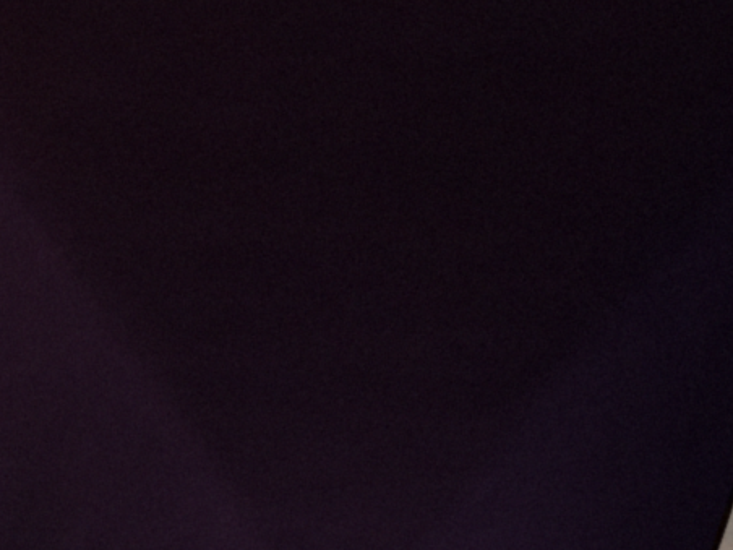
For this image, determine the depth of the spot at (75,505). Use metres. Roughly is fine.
0.10m
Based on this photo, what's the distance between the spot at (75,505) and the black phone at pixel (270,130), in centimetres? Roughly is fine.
4cm
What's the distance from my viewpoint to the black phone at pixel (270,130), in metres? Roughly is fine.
0.08m
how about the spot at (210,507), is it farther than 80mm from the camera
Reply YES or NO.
YES
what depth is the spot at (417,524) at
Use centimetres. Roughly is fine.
10cm
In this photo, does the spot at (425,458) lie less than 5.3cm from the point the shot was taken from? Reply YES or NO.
NO
